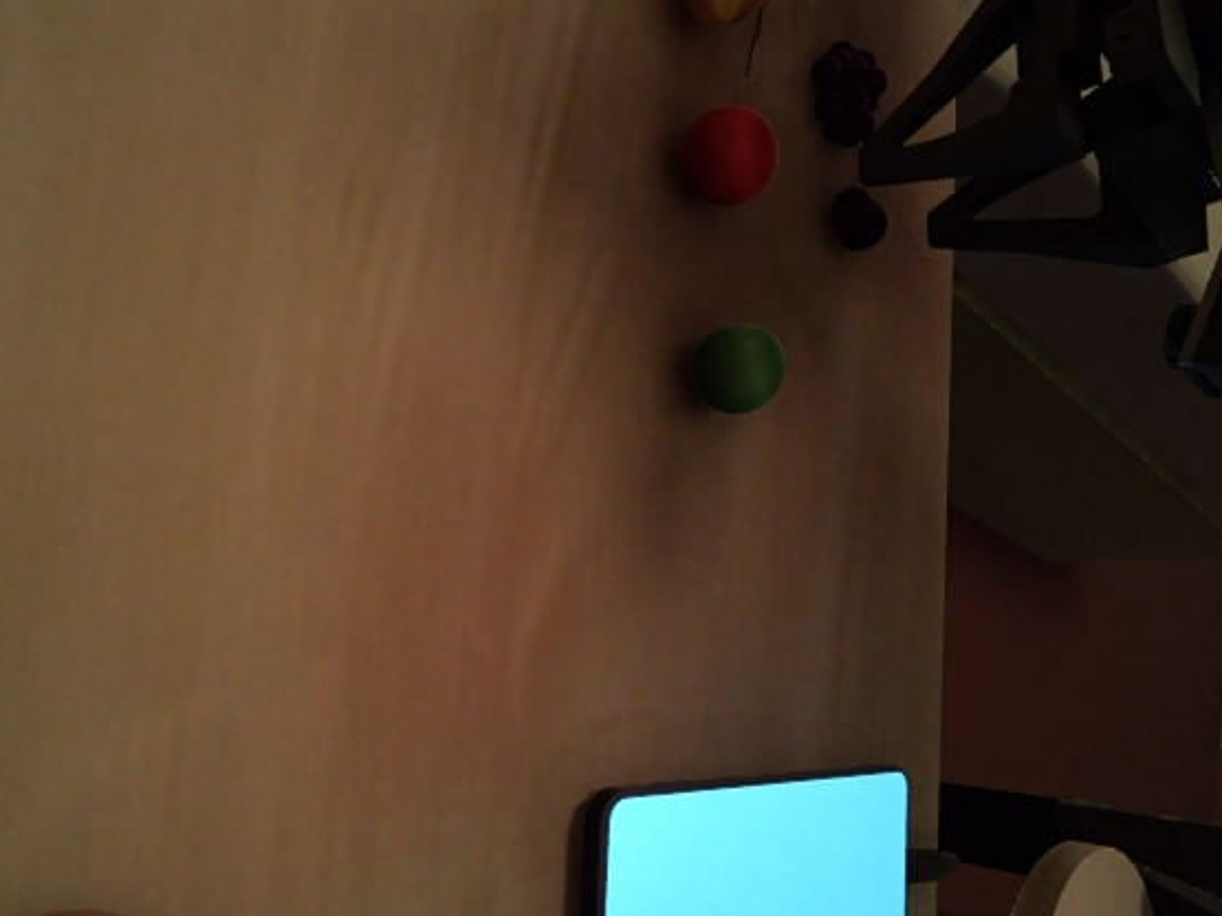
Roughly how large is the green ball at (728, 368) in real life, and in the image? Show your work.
True size ≈ 2.9 cm
Endpoints: (689, 368), (786, 368)
Size in the image = 786 - 689 = 97 px
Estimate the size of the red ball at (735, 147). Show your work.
True size ≈ 2.9 cm
Endpoints: (692, 191), (765, 119)
Size in the image = sqrt((765 - 692)^2 + (191 - 119)^2) = 103 px
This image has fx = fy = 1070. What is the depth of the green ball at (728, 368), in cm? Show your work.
Depth = focal length * true size / size in the image = 1070 * 2.9 / 97 = 32.0 cm
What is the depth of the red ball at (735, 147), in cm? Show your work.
Depth = focal length * true size / size in the image = 1070 * 2.9 / 103 = 30.1 cm
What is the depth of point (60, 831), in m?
0.206
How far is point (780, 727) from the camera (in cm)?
36.1
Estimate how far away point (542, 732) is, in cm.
29.0
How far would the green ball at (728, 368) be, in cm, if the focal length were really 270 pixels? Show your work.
Depth = focal length * true size / size in the image = 270 * 2.9 / 97 = 8.1 cm
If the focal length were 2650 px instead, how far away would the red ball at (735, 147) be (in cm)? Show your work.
Depth = focal length * true size / size in the image = 2650 * 2.9 / 103 = 74.6 cm
